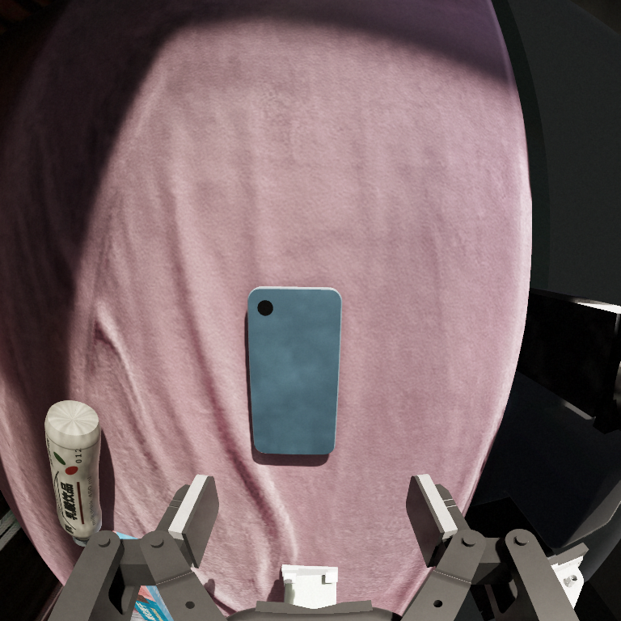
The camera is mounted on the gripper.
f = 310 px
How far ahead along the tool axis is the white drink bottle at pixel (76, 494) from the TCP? approximately 7.7 cm
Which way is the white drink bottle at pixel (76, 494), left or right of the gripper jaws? left
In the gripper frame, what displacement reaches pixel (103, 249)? 18.5 cm to the left, 11.6 cm up, 12.5 cm forward
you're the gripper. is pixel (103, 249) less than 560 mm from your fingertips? yes
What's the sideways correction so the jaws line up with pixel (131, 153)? 15.7 cm to the left
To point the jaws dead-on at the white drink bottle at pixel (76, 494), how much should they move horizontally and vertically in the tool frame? 24.4 cm to the left, 12.5 cm down
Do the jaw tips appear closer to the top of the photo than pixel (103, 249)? no
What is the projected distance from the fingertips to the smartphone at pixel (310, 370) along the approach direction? approximately 12.1 cm
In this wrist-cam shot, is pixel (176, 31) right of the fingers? no
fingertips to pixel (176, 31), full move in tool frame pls 13.0 cm to the left, 33.3 cm up, 12.0 cm forward
